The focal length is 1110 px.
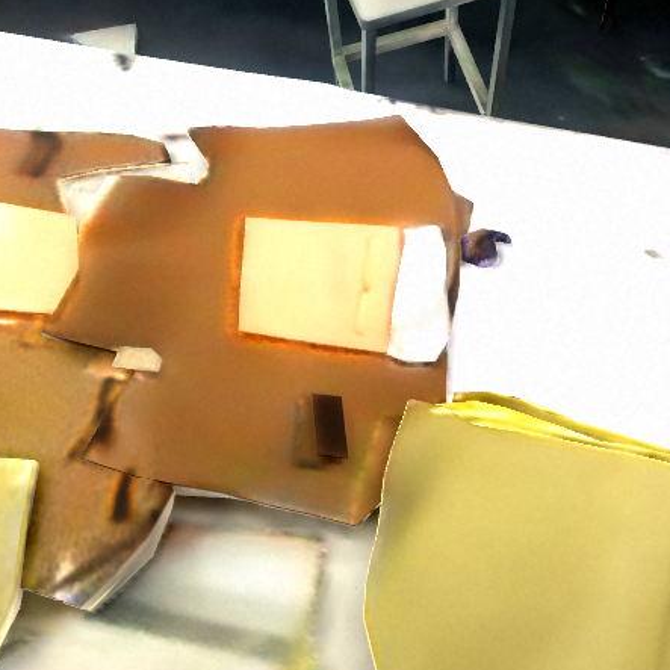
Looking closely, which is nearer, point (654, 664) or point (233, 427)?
point (654, 664)

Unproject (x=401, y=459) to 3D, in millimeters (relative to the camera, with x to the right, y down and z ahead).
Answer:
(79, 147, 1300)

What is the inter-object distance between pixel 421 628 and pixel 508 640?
3.83 inches

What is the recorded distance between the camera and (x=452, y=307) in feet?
4.703

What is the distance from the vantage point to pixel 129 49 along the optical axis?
2653mm

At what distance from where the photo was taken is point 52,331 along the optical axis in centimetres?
132.3

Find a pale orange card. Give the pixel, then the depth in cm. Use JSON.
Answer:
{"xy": [309, 289], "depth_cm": 143.1}

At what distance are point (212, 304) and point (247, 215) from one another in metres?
0.167

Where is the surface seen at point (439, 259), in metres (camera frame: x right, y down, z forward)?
(0.138, -0.100, 1.467)

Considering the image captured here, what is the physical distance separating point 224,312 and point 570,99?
145.6 cm

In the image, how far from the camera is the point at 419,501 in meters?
1.278

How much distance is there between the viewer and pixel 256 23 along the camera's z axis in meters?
2.715

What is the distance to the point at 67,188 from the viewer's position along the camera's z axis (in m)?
1.538

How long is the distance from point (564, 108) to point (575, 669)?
1656mm

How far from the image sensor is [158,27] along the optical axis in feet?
8.923

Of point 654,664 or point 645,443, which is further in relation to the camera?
point 645,443

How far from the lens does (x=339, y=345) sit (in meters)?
1.391

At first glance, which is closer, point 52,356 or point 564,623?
point 564,623
